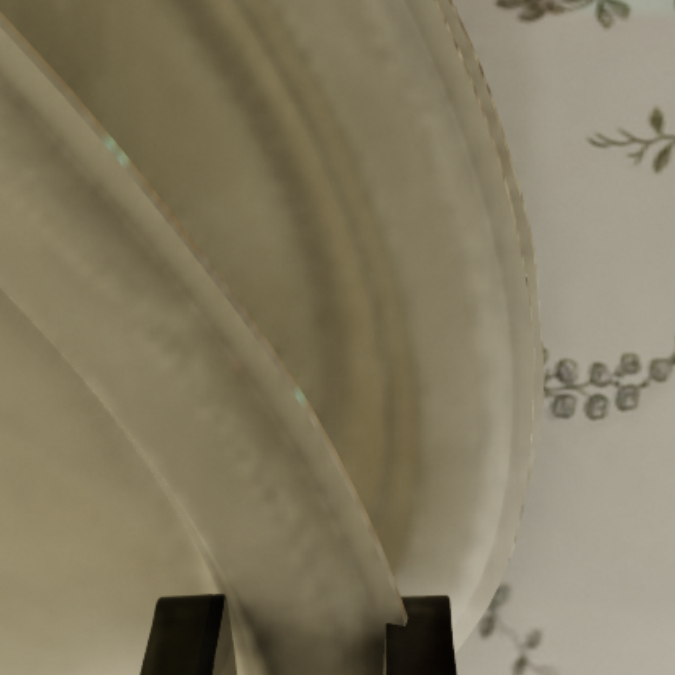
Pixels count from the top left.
[request] I need the actual distance from the spot at pixel (644, 146) to the spot at pixel (542, 172), not the on-screen one. Measure in centimetres.
[reply] 2.1
[request] I need the actual distance from the spot at pixel (469, 226) to the spot at pixel (275, 622), not the on-screen one. Measure in centimetres.
[reply] 5.0
[request] I need the actual distance from the spot at pixel (448, 318) to the spot at pixel (571, 145), not the on-screen one. Measure in centimetres.
[reply] 9.2
[request] How much farther off is the spot at pixel (571, 145) than the spot at pixel (275, 622)? Measure in centimetres.
[reply] 10.1
